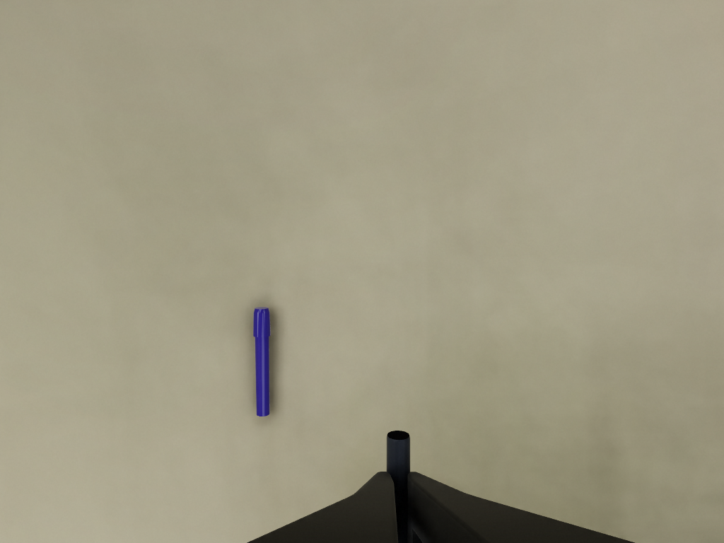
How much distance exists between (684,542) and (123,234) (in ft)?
0.98

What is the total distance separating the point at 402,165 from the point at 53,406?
197 millimetres

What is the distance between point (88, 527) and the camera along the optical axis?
214 mm

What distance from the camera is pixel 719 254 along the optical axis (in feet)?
0.68

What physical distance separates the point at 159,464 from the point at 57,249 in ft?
0.36

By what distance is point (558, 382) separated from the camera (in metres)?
0.21

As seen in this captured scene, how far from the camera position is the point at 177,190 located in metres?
0.20

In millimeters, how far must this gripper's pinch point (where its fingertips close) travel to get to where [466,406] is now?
109

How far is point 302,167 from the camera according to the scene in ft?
0.67

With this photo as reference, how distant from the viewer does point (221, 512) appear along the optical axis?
0.21 metres

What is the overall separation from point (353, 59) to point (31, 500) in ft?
0.83

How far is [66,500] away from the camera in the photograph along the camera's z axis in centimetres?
21.3

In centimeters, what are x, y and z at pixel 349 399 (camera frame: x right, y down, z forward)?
(-0.6, 6.0, 21.0)

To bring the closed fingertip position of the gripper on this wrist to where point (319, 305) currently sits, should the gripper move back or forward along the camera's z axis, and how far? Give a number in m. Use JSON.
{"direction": "forward", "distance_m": 0.098}

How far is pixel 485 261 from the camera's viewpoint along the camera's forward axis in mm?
207

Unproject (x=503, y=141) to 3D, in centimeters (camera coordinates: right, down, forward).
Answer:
(6.4, -5.8, 20.4)

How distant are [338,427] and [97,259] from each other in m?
0.14

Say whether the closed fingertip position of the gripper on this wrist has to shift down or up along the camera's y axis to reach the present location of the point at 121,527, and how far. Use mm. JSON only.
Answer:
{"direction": "down", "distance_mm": 66}

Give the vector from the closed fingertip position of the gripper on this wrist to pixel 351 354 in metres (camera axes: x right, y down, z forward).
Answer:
(-0.013, -0.017, 0.099)

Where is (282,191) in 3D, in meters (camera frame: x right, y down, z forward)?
(-0.036, -0.036, 0.205)

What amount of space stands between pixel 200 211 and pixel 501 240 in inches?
5.43

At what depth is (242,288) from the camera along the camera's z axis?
0.681ft
